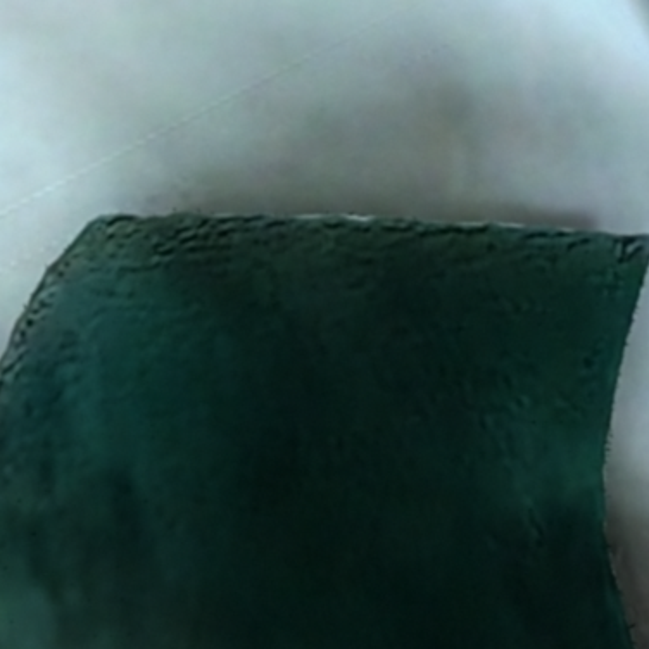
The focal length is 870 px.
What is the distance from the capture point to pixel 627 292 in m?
0.093

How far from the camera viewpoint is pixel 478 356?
90 millimetres

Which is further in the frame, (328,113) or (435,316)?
(328,113)

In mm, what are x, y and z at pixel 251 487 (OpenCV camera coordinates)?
(-7, 16, 84)

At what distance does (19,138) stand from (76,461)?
0.056 metres

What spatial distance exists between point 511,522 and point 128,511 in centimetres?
3.7

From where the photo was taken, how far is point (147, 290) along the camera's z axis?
0.094 m

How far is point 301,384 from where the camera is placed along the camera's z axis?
89 millimetres

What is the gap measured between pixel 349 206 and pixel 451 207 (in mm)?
14

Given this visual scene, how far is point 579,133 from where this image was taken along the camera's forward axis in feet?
0.400

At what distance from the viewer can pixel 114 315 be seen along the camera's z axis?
0.304 feet

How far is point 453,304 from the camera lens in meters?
0.092

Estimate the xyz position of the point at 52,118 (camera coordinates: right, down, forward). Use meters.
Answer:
(-0.037, -0.028, 0.125)

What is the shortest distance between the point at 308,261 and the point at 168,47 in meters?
0.053

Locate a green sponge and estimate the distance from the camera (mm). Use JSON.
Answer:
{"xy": [387, 560], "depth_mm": 81}

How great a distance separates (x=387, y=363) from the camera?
89 millimetres

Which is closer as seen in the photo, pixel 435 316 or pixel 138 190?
pixel 435 316
